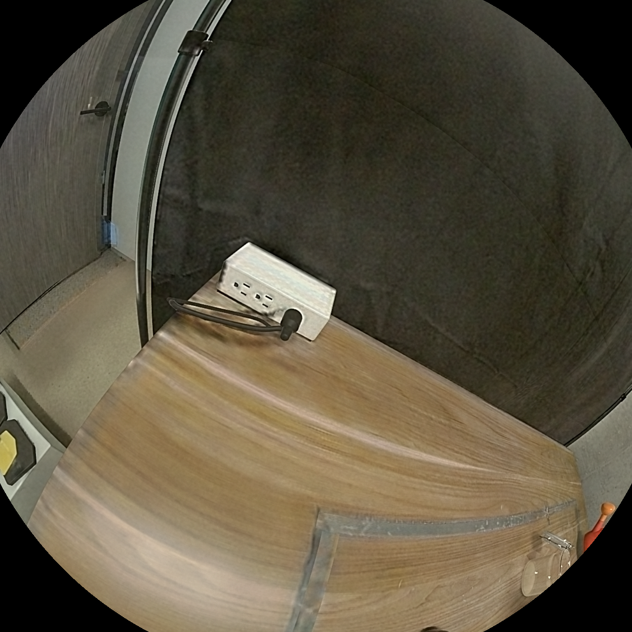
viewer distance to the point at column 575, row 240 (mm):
217
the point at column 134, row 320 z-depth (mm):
1058
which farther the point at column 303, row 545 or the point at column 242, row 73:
point at column 242, row 73
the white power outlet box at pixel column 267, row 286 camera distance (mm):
272
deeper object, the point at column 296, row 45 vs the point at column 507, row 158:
point at column 507, row 158
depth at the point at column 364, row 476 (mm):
210
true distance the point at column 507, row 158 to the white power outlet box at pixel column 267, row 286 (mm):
333
